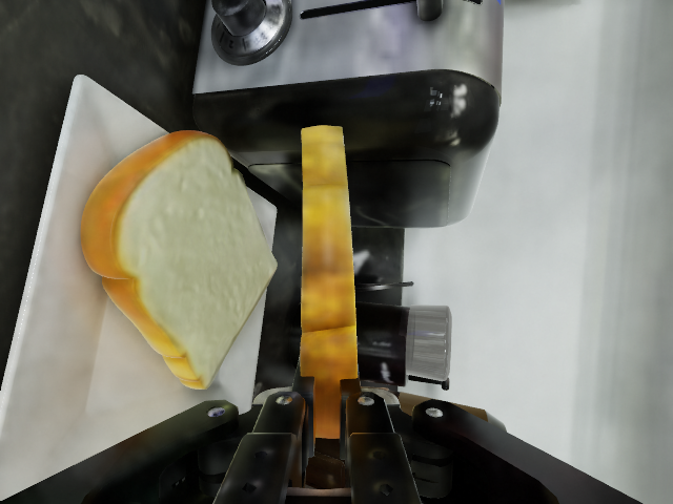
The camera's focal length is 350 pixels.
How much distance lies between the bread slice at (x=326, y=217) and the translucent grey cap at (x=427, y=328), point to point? Straight line: 24.6 cm.
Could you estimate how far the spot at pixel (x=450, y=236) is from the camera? Maybe 52.3 cm.
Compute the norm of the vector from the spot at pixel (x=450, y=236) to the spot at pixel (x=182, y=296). Around 41.9 cm.
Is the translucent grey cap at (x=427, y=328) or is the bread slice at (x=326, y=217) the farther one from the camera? That's the translucent grey cap.
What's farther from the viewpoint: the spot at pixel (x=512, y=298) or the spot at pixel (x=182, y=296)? The spot at pixel (x=512, y=298) lies farther out.
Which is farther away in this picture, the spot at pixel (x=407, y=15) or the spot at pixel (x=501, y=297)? The spot at pixel (x=501, y=297) is the more distant one.
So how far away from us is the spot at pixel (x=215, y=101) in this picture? The depth is 21.0 cm.
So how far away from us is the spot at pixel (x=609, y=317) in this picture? The spot at pixel (x=609, y=317) sits about 47.0 cm away.
